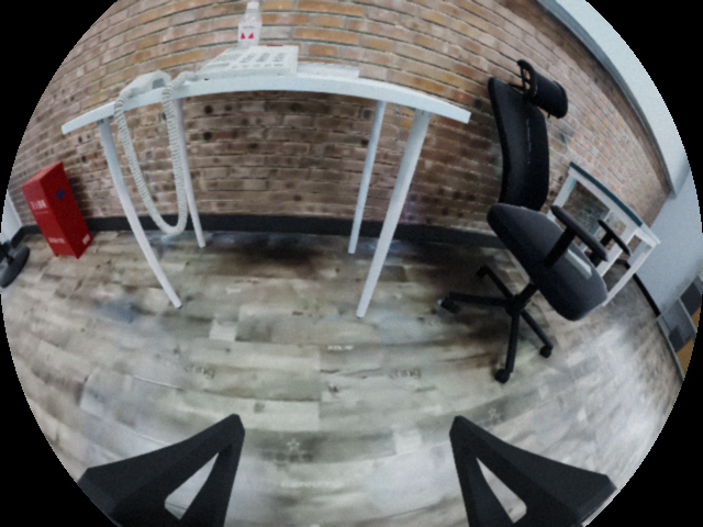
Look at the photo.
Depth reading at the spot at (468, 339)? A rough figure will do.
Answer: around 0.90 m
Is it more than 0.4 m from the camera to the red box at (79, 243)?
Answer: yes
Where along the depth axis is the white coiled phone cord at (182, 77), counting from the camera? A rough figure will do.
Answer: around 0.22 m
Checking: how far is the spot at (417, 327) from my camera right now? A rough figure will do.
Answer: around 0.91 m
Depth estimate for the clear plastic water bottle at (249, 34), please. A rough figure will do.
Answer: around 0.40 m
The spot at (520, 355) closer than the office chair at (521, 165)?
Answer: no
